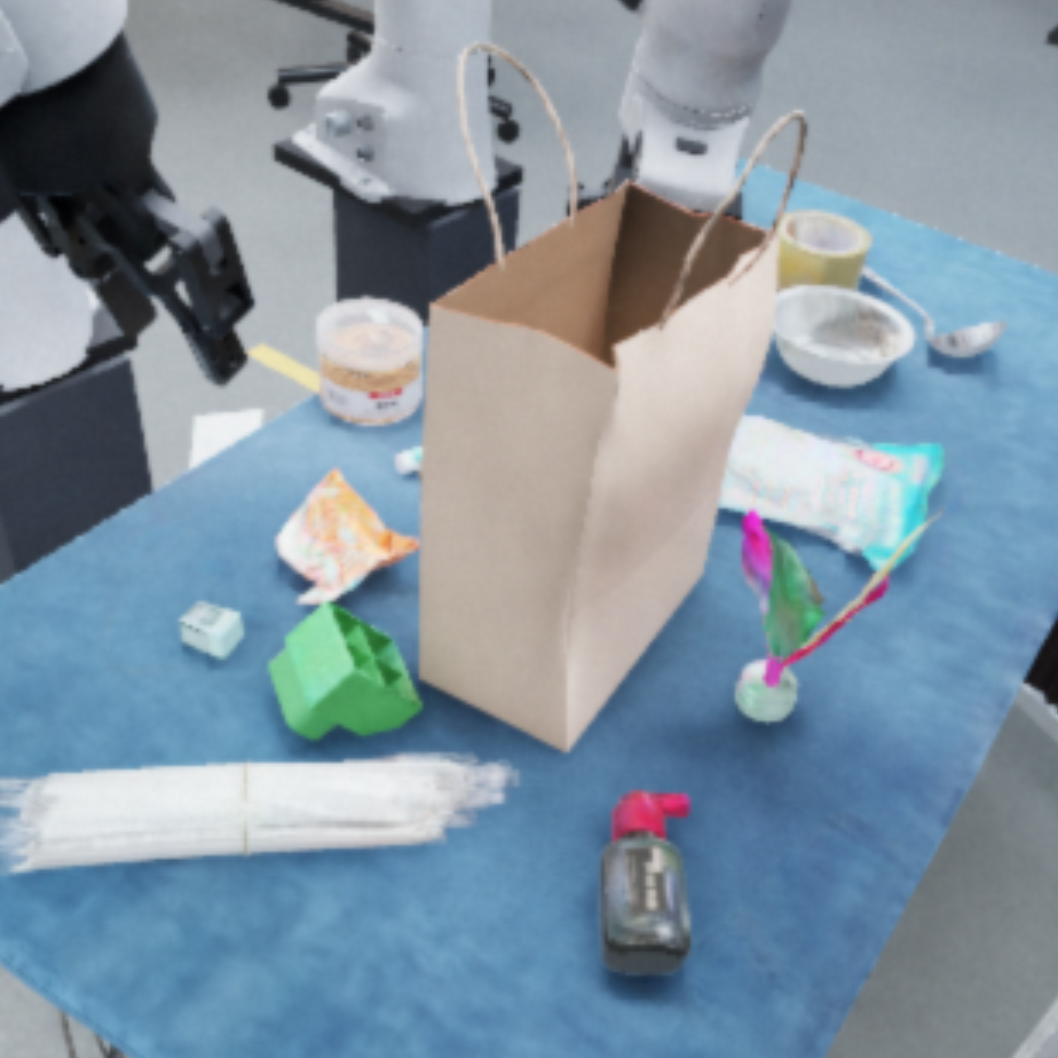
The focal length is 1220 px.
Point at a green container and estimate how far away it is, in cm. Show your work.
Pixel: (376, 692)
Edges: (311, 615), (363, 734)
Size in the image = sqrt((363 - 311)**2 + (734 - 615)**2) = 130 px
Actual size ~ 7.9 cm
Depth = focal length * actual size / size in the image = 1220 * 7.9 / 130 = 74.1 cm
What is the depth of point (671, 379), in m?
0.637
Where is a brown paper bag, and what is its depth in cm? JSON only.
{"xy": [561, 534], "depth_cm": 65.4}
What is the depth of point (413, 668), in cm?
78.8
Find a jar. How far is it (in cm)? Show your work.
Pixel: (379, 393)
Edges: (319, 385), (422, 389)
Size in the image = sqrt((422 - 319)**2 + (389 - 385)**2) = 103 px
Actual size ~ 7.9 cm
Depth = focal length * actual size / size in the image = 1220 * 7.9 / 103 = 93.6 cm
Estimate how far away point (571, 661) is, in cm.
72.8
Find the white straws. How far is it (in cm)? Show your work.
Pixel: (365, 788)
Edges: (246, 762), (253, 851)
Size in the image = sqrt((253 - 246)**2 + (851 - 762)**2) = 89 px
Actual size ~ 4.8 cm
Depth = focal length * actual size / size in the image = 1220 * 4.8 / 89 = 65.8 cm
